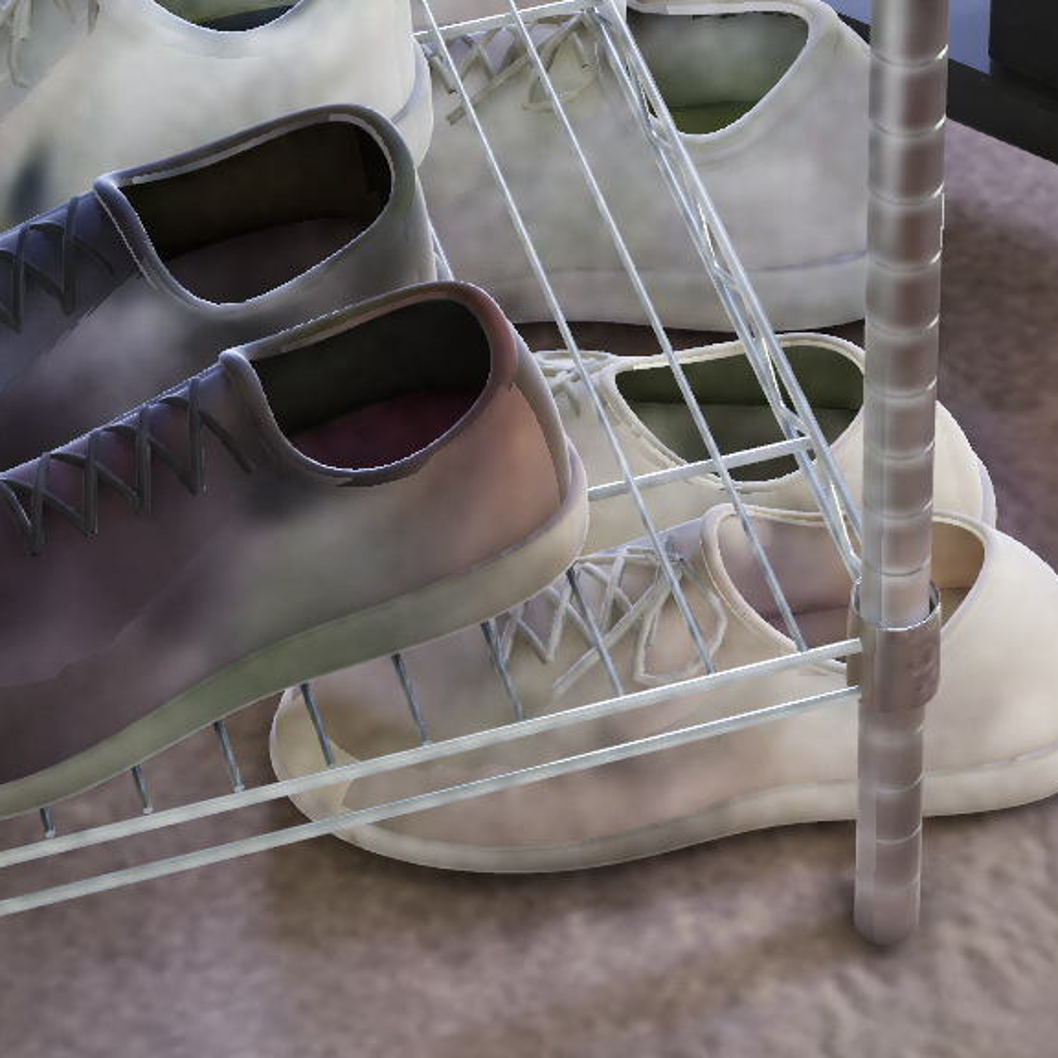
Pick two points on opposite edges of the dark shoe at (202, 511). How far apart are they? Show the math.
Real size ≈ 9.8 cm
Edge pixels: (155, 398), (279, 692)
Size in pixels = √((279 - 155)² + (692 - 398)²) = 319 px
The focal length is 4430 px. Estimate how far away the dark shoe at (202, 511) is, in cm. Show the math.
Depth = focal length · real size / size in pixels = 4430 · 9.8 / 319 = 136.1 cm
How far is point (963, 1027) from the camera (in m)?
1.459
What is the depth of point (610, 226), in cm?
150.8
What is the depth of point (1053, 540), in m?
1.614
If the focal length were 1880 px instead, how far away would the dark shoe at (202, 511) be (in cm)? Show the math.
Depth = focal length · real size / size in pixels = 1880 · 9.8 / 319 = 57.8 cm
